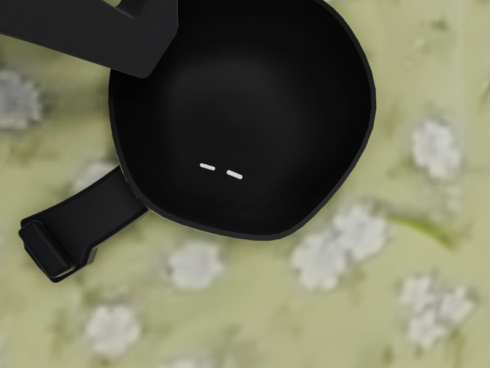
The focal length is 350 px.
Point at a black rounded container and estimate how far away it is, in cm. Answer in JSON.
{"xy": [230, 148], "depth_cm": 11.3}
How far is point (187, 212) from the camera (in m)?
0.104
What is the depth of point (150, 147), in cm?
10.7
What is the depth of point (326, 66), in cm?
10.5
